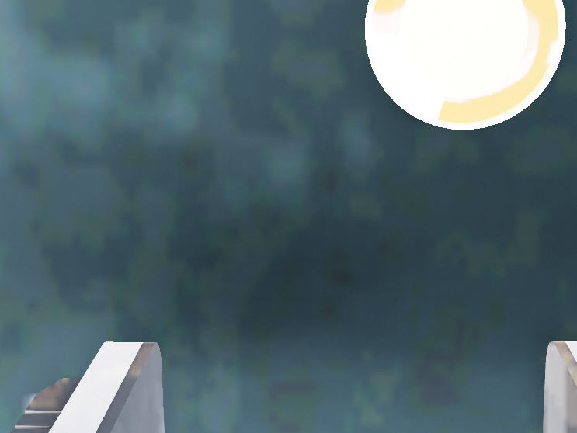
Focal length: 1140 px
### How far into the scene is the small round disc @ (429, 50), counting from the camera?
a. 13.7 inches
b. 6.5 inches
b

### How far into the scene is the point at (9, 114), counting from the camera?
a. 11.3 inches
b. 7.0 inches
b

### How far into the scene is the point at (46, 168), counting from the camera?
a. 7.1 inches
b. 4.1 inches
a

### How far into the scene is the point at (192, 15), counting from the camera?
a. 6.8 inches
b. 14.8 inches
a

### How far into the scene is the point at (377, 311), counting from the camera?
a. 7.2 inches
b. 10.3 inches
a

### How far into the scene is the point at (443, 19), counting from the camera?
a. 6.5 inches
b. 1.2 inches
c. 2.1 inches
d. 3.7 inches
a

